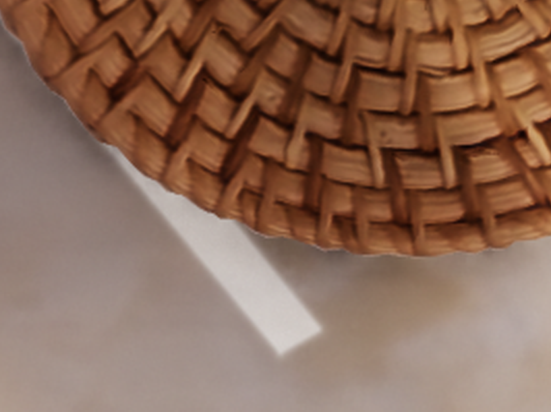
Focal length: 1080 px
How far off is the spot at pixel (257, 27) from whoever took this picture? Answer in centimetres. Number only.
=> 12.4
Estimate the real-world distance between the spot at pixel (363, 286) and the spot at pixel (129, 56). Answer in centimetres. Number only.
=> 4.6
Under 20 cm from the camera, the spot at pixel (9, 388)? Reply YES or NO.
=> YES
